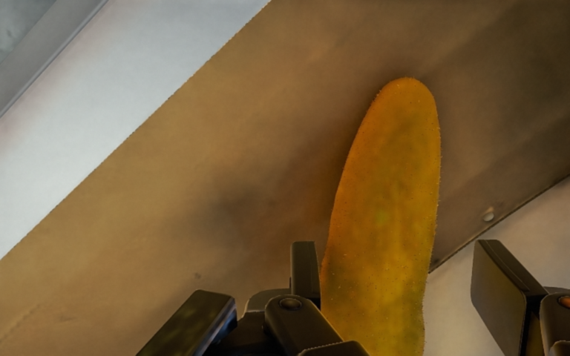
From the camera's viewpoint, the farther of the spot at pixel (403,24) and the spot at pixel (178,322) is the spot at pixel (403,24).
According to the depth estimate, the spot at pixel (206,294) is 4.5 inches from the camera.
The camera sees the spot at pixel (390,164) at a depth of 5.5 inches.
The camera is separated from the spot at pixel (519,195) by 7.7 inches.
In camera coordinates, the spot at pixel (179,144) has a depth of 5.6 inches.
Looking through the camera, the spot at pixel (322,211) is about 6.8 inches away.
